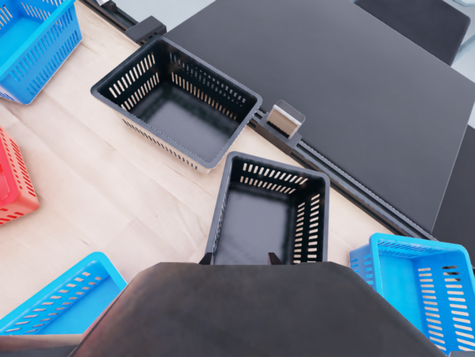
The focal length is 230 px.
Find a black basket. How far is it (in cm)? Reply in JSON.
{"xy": [253, 214], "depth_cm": 28.5}
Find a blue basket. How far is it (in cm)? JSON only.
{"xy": [84, 310], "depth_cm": 22.2}
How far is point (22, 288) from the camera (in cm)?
22.3
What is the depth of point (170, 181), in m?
0.285
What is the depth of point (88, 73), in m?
0.319
